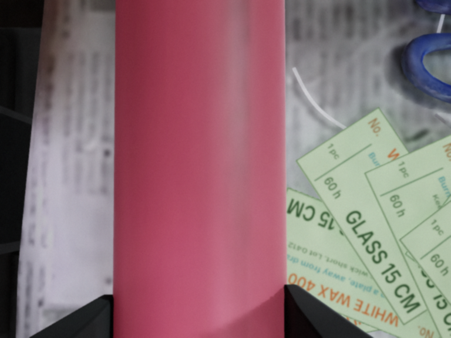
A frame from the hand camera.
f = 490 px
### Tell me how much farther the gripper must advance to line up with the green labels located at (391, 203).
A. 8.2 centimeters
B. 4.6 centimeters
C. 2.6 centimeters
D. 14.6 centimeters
A. 8.2 centimeters

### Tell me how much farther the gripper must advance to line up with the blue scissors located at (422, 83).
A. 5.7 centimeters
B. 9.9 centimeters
B. 9.9 centimeters

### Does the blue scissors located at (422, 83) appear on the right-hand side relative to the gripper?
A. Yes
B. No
A. Yes

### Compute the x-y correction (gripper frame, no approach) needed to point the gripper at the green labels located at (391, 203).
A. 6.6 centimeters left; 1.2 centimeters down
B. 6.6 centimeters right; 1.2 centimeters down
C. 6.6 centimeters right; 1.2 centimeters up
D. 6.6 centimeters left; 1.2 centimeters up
B. 6.6 centimeters right; 1.2 centimeters down

